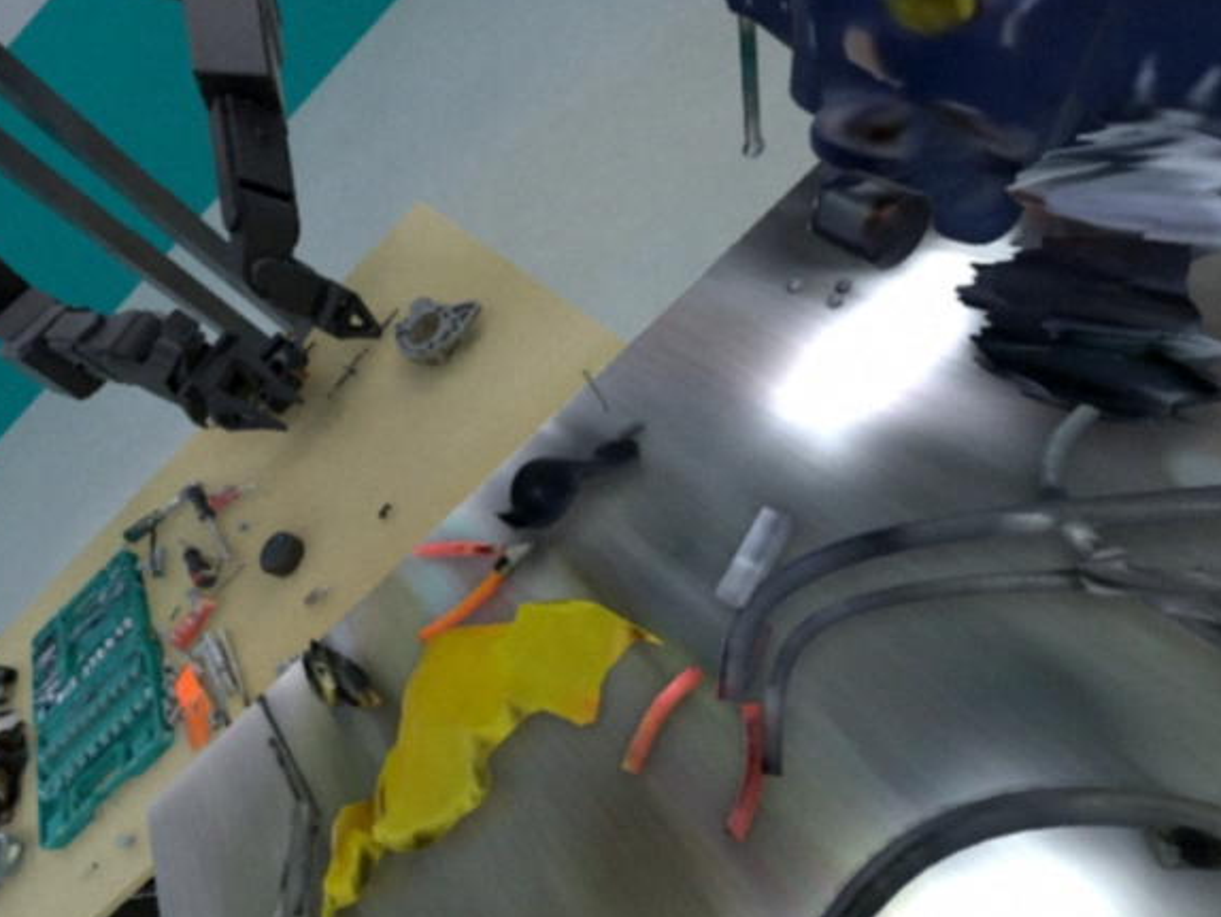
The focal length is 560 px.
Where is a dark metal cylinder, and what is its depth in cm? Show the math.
Position in the image: (868, 220)
Endpoints: (819, 192), (921, 241)
Apparent span = sqrt((921 - 819)^2 + (241 - 192)^2) = 113 px
Physical span ≈ 9.4 cm
Depth = focal length * physical span / apparent span = 560 * 9.4 / 113 = 46.6 cm
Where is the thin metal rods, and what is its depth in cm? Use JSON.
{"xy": [305, 915], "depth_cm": 49.0}
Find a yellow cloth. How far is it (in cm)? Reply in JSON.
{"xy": [445, 724], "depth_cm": 47.3}
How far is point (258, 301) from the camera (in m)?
1.15
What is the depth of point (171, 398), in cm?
64.2
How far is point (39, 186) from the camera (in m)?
0.84
